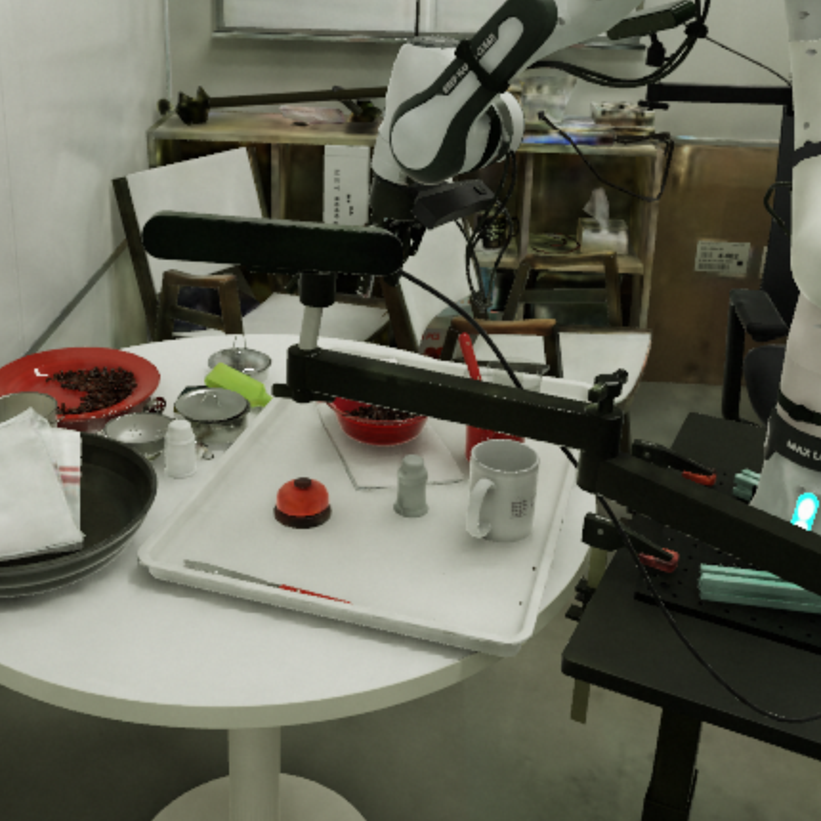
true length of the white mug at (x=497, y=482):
0.12 meters.
